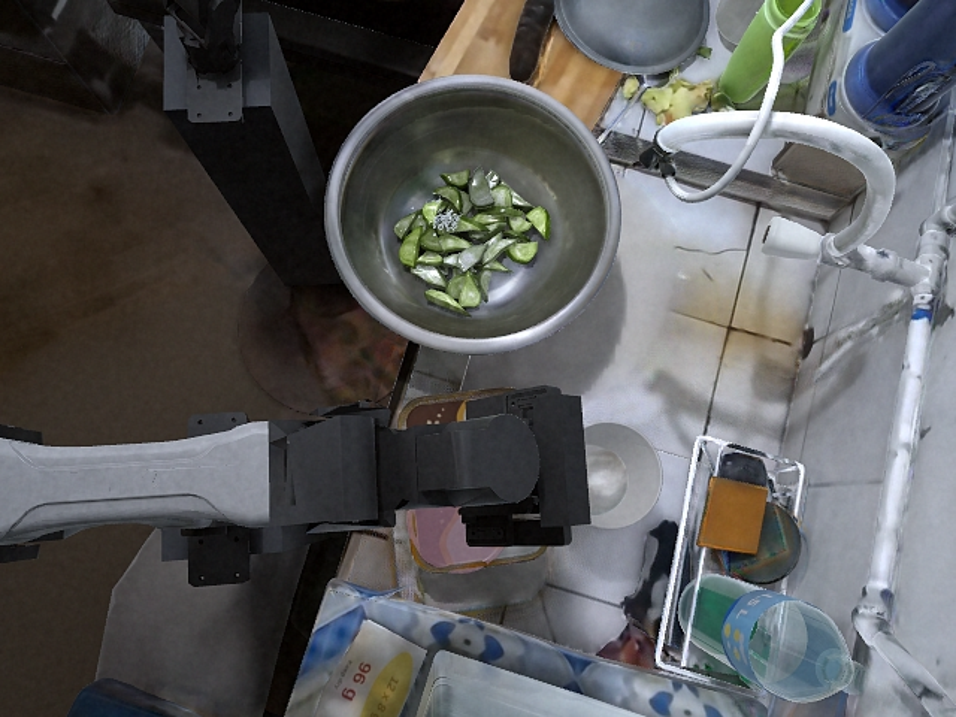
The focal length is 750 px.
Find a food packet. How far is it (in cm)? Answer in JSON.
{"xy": [375, 668], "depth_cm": 78.2}
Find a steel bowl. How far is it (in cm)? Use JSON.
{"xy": [584, 179], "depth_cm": 92.1}
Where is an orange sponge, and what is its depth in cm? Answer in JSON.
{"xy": [737, 505], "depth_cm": 86.7}
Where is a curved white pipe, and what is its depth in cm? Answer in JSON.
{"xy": [787, 123], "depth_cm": 56.7}
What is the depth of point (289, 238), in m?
1.475
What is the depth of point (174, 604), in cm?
146.0
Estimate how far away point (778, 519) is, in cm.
86.6
